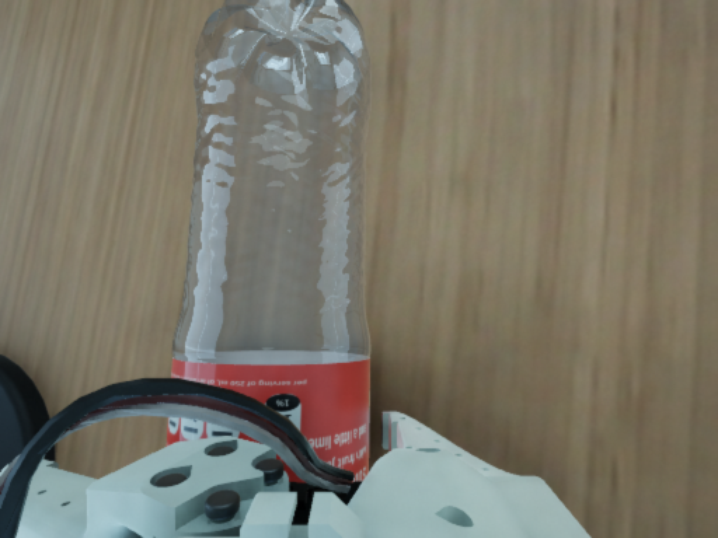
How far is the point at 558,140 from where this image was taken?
157 mm

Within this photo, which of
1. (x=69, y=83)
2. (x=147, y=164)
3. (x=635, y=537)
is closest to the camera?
(x=635, y=537)

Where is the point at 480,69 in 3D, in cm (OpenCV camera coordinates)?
(4.9, -8.1, 16.9)

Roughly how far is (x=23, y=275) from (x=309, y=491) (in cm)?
22.8

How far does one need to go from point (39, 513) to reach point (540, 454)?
14.1cm

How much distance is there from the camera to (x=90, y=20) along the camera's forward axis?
0.765ft

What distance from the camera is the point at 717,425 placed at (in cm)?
13.2

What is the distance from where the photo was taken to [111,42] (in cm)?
22.6

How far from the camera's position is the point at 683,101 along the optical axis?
0.148 metres

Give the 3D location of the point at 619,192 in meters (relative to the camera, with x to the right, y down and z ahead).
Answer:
(0.093, -0.027, 0.149)

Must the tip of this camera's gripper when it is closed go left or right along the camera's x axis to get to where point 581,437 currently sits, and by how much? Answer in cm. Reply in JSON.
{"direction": "right", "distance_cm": 8.4}

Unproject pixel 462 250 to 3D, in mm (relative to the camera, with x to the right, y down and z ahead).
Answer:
(40, -7, 161)

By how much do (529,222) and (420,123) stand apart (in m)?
0.060

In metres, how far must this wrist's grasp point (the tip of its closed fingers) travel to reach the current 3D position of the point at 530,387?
0.070

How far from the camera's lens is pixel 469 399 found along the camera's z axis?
153 millimetres

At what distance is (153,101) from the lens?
213 millimetres

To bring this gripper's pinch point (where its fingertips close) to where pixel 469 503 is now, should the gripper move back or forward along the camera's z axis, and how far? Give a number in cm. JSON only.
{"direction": "back", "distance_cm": 8.8}

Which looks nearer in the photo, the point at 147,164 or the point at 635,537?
the point at 635,537

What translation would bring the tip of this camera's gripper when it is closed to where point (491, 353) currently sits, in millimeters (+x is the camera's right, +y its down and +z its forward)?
(57, -21, 9)

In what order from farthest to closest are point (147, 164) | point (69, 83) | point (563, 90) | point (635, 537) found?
point (69, 83) → point (147, 164) → point (563, 90) → point (635, 537)

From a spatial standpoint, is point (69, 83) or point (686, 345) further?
point (69, 83)

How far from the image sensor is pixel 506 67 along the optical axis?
0.166 m

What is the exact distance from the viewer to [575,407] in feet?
0.471

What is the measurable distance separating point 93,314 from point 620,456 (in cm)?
23.1

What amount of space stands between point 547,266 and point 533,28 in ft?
0.315

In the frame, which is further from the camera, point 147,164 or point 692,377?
point 147,164

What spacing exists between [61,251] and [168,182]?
0.071m
